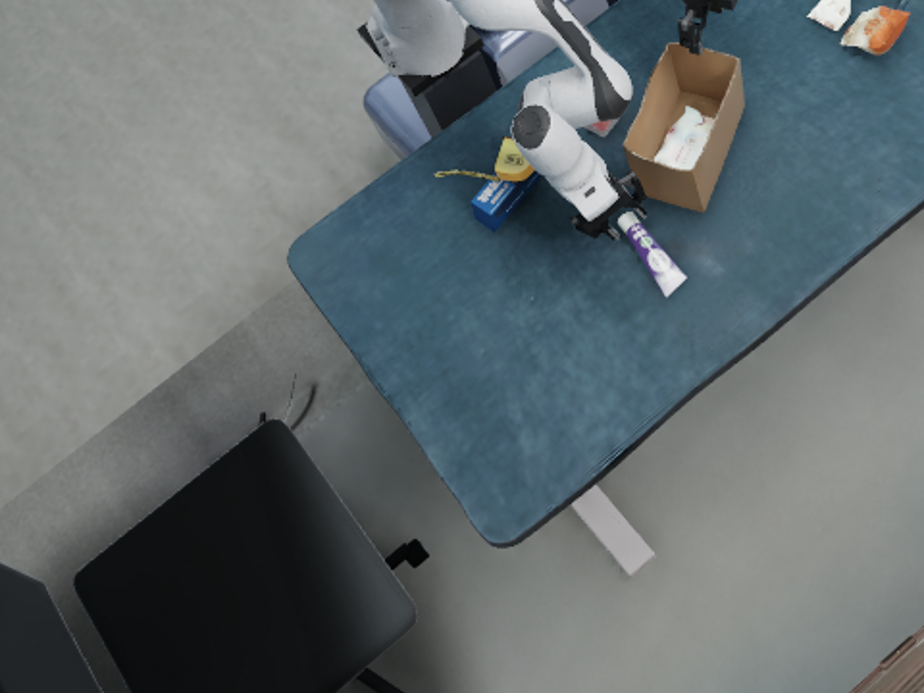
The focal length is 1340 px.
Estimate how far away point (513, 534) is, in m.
2.124
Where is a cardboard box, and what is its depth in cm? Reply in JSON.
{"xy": [711, 76], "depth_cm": 238.5}
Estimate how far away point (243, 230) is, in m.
3.431
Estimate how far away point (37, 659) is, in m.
2.143
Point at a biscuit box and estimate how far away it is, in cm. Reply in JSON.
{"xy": [491, 214], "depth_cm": 237.5}
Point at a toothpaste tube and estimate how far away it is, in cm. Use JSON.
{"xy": [643, 245], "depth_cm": 230.6}
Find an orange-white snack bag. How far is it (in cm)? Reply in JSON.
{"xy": [884, 22], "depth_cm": 238.9}
